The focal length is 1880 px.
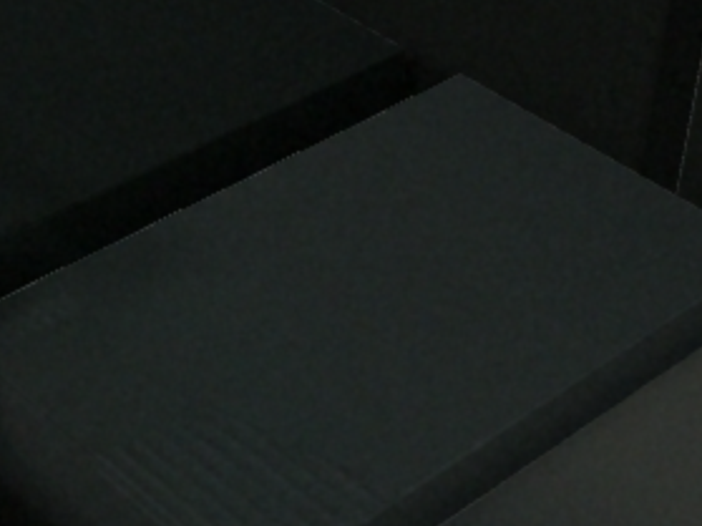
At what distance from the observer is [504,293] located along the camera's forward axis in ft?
2.721

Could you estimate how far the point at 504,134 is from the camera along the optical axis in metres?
0.931

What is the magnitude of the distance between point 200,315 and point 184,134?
0.482ft

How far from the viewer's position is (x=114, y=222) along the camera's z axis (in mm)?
898

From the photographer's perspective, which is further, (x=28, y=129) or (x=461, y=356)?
(x=28, y=129)

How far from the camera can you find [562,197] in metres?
0.890

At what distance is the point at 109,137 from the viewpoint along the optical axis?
36.21 inches

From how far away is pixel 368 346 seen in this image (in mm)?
796

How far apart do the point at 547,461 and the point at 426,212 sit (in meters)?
0.156

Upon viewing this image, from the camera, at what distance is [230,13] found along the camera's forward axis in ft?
3.348

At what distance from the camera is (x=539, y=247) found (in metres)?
0.857

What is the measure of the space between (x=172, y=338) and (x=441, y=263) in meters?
0.131

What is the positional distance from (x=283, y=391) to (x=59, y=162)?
0.199 metres

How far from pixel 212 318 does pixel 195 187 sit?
13.8 cm

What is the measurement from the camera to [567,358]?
0.796 m

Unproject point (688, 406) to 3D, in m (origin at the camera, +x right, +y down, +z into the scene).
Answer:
(0.143, 0.061, 0.799)

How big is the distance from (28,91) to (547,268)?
0.935 feet

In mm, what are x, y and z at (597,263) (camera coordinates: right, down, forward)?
(111, 0, 850)

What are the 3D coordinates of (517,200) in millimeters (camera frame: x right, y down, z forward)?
(78, -30, 887)
